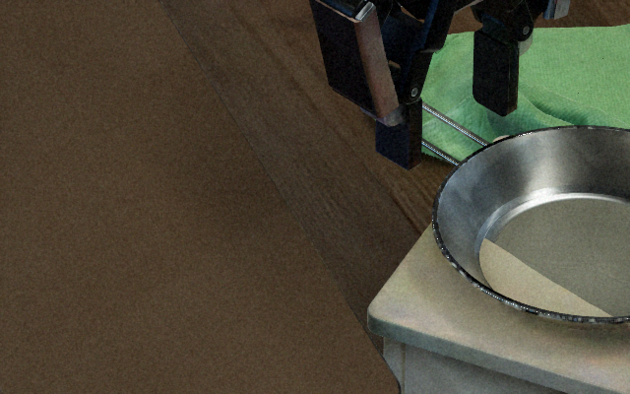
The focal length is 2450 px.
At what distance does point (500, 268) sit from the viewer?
1.055m

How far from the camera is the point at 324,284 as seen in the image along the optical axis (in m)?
1.023

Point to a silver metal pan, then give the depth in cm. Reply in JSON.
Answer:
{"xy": [503, 202], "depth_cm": 108.7}

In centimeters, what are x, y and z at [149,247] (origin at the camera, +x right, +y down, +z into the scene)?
(-7.1, 2.2, 104.5)

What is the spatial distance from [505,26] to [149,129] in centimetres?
16.9

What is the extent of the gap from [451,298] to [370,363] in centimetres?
7.1

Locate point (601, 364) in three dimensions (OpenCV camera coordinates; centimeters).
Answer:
(11.7, 6.9, 100.4)

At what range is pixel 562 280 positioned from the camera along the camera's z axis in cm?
104.8

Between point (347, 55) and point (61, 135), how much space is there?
6.50 inches

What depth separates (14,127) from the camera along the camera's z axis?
1118 mm

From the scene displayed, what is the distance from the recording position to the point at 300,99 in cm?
135.6

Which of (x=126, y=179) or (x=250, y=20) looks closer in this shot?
(x=126, y=179)

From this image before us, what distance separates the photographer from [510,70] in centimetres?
109.0

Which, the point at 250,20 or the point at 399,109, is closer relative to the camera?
the point at 399,109

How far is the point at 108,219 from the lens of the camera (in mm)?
1062

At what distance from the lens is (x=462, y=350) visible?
101.6 centimetres

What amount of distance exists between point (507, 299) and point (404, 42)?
12.0cm

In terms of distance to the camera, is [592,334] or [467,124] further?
[467,124]
